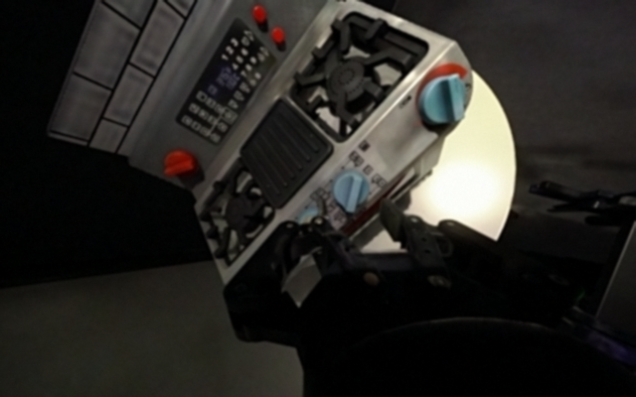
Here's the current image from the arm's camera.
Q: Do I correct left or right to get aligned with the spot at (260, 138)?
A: Left
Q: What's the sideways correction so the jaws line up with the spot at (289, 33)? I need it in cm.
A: Left by 6.5 centimeters
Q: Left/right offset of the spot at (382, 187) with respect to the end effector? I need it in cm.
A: Right by 4.2 centimeters
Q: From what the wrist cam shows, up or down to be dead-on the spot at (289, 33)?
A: Up
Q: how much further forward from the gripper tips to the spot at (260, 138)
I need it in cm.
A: 12.0 centimeters
